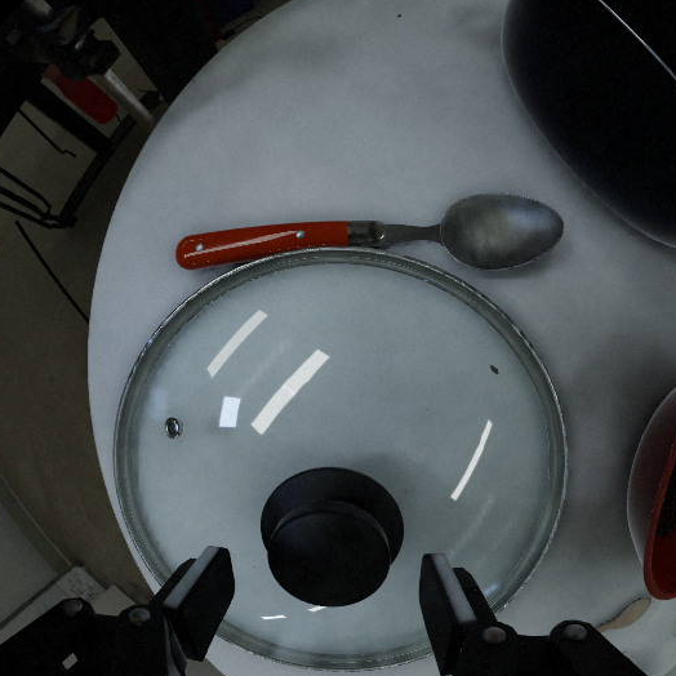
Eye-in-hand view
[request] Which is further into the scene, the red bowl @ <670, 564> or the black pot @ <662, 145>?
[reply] the red bowl
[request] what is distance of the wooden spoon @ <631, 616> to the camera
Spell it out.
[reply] thirteen centimetres
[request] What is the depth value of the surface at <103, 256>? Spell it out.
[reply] seventeen centimetres
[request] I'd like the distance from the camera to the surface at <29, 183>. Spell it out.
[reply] one hundred centimetres
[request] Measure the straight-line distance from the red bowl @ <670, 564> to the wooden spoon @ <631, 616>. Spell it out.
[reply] nine centimetres
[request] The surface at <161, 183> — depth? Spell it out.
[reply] seventeen centimetres
